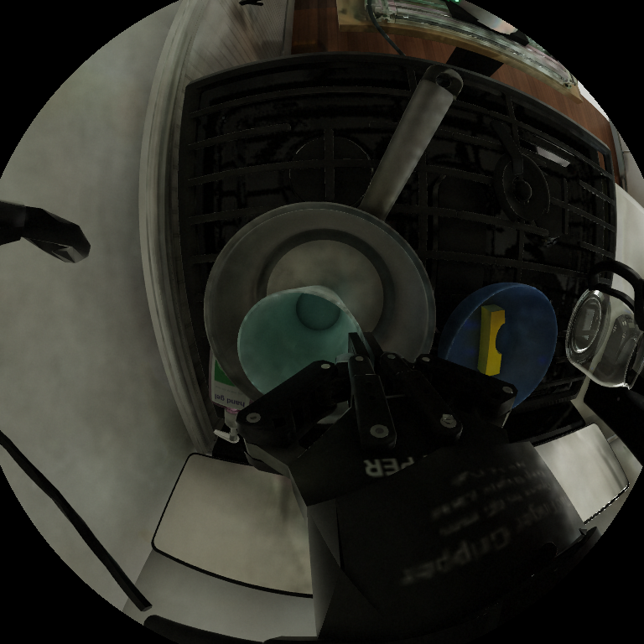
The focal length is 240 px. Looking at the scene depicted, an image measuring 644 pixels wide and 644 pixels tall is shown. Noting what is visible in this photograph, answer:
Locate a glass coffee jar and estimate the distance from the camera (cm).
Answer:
(585, 349), 20.6 cm

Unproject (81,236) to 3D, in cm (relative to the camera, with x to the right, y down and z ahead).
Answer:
(-4.7, -1.7, 2.9)

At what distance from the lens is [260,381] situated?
6.91 inches

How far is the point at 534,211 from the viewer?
0.208 meters

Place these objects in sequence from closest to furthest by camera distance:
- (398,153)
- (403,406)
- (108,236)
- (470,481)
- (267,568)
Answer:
(470,481)
(403,406)
(398,153)
(267,568)
(108,236)

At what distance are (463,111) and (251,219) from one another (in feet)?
1.172

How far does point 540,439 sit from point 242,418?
1.622 ft

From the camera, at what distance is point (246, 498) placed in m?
0.240

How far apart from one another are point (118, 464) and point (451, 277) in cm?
52.7

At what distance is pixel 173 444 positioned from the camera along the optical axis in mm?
346

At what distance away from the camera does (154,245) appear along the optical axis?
28.9 centimetres

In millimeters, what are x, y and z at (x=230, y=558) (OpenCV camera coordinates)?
(-103, 265, 166)

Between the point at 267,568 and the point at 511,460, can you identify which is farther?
the point at 267,568

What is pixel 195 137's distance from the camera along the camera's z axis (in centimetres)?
22.2

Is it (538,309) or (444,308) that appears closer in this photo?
(538,309)

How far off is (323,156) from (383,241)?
0.152 metres

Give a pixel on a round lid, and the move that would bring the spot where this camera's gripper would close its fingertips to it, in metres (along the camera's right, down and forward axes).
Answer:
(511,164), offset (0.209, -0.213, 0.020)

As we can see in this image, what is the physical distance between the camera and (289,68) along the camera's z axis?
0.181 m

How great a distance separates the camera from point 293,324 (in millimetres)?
266
